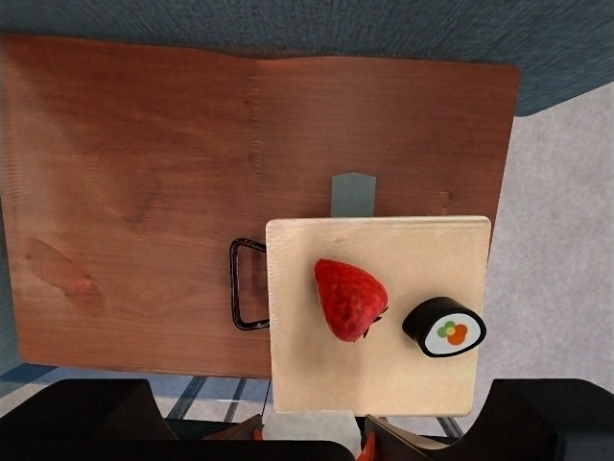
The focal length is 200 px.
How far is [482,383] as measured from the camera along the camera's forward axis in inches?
40.29

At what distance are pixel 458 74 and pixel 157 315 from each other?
18.18 inches

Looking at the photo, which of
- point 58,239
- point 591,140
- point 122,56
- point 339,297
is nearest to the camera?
point 339,297

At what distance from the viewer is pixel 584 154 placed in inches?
34.69

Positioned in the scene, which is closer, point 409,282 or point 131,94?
point 409,282

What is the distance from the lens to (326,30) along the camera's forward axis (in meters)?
0.19

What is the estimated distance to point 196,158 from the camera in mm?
237

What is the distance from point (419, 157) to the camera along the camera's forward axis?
233 millimetres

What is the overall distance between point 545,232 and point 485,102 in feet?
3.78

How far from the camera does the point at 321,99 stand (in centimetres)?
22.7

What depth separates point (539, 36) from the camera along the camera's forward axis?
0.19m

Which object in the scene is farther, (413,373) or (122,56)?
(122,56)

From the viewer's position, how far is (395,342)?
0.15 metres

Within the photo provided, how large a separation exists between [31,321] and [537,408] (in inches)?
18.70

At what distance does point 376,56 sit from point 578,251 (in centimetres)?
141.7

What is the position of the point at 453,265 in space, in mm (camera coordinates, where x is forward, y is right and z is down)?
(139, 102, 24)

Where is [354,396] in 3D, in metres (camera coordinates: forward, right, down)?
(0.153, 0.036, 0.127)
